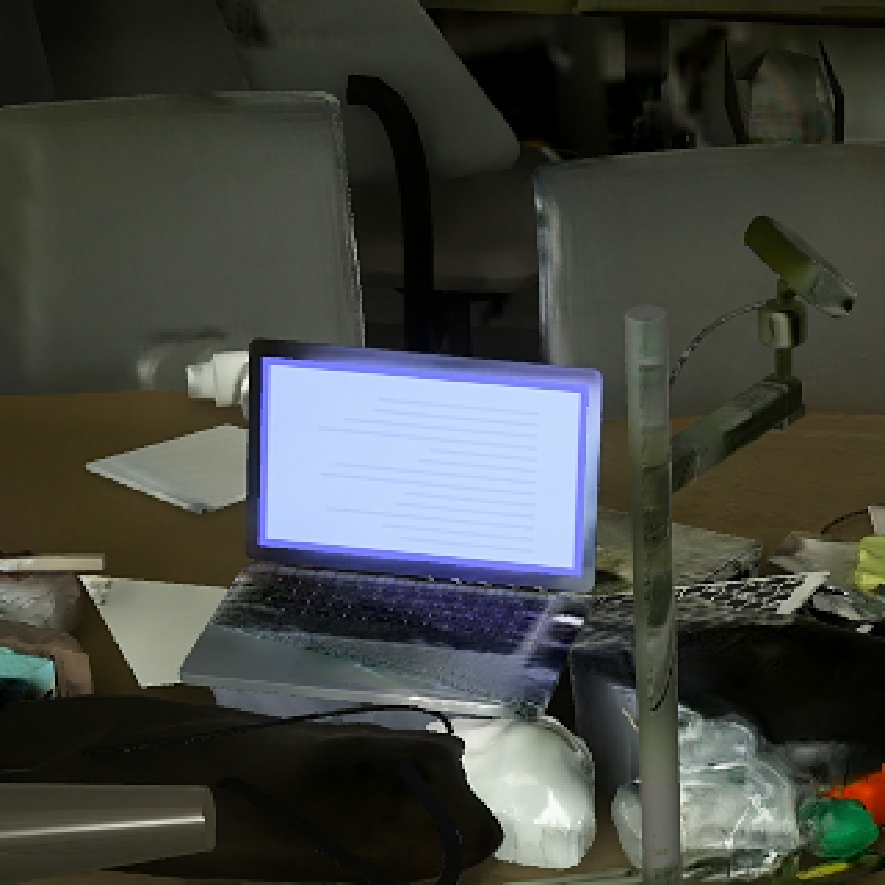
### Please work out how wide the laptop at 396,452 is. Use m. A rough figure will do.
0.3m

### Find the depth of the laptop at 396,452. Use m. A rough figure will do.
4.4m

